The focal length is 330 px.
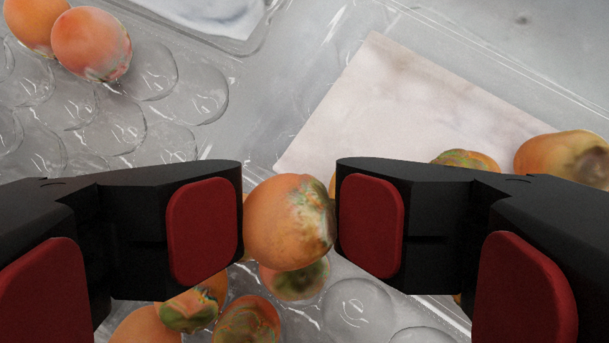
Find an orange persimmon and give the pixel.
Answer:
[280,209]

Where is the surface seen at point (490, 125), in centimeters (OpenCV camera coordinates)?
(12.5, -3.1, 23.5)

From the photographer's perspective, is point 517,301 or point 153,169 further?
point 153,169

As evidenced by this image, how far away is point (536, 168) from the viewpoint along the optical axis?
0.648ft

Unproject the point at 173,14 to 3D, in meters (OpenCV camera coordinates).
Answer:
(-0.096, -0.115, 0.237)

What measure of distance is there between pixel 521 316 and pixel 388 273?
5.3 cm

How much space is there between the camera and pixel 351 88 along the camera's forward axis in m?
0.244

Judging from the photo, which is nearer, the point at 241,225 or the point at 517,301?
the point at 517,301

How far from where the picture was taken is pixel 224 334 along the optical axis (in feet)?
0.579

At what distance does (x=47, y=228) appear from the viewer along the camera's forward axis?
6.1cm

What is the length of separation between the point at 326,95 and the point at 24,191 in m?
0.195

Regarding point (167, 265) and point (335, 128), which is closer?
point (167, 265)

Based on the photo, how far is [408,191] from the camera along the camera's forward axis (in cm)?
10.4

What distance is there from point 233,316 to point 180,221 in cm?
10.6

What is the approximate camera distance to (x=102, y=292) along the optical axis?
94 mm

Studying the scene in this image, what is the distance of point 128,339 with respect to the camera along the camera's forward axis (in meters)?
0.175

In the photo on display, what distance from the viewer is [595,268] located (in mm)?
50

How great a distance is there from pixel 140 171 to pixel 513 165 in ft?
0.719
